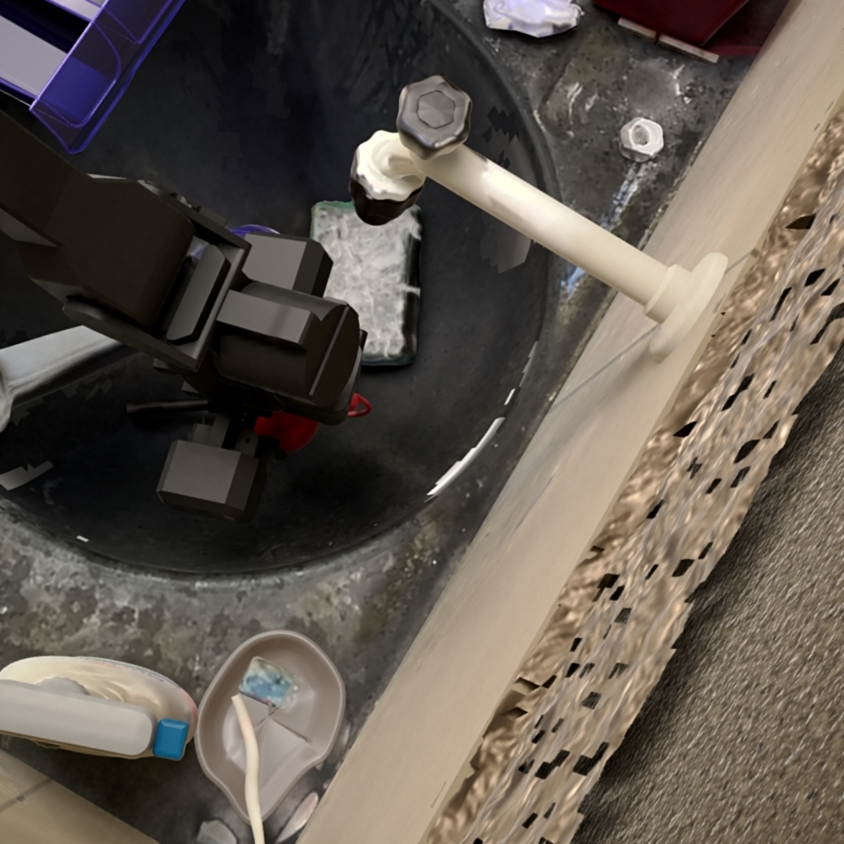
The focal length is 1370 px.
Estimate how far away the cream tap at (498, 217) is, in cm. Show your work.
Real span ≈ 16.9 cm
Endpoints: (356, 150), (701, 312)
Apparent span = √((701 − 356)² + (312 − 150)²) = 381 px
Distance = focal length × real span ÷ apparent span = 1370 × 16.9 ÷ 381 = 60.8 cm
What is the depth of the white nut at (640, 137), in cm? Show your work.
Real span ≈ 3.0 cm
Endpoints: (639, 117), (642, 161)
Apparent span = √((642 − 639)² + (161 − 117)²) = 44 px
Distance = focal length × real span ÷ apparent span = 1370 × 3.0 ÷ 44 = 93.4 cm
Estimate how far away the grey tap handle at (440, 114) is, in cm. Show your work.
Real span ≈ 3.2 cm
Endpoints: (397, 130), (471, 103)
Apparent span = √((471 − 397)² + (130 − 103)²) = 79 px
Distance = focal length × real span ÷ apparent span = 1370 × 3.2 ÷ 79 = 55.5 cm
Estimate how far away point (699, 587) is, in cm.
42.3
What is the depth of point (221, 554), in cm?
91.9
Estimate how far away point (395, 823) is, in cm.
54.1
